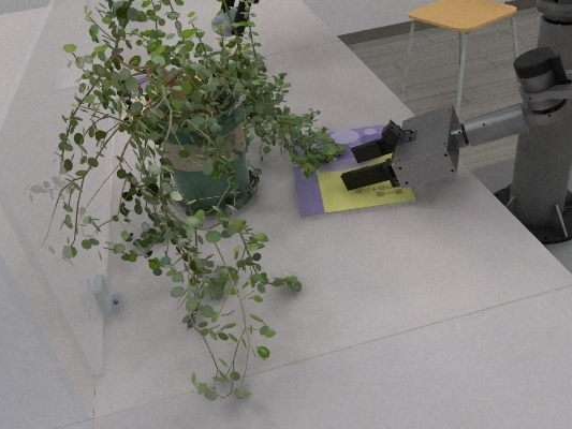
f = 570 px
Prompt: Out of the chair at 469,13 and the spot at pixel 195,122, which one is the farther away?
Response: The chair at 469,13

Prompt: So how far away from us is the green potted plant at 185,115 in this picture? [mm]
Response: 665 millimeters

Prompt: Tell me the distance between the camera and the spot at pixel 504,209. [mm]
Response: 829 millimeters

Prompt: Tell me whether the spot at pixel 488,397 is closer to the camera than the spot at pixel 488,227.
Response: Yes

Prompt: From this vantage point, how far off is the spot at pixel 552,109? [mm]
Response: 766 millimeters

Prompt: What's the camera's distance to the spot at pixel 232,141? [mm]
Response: 810 millimeters

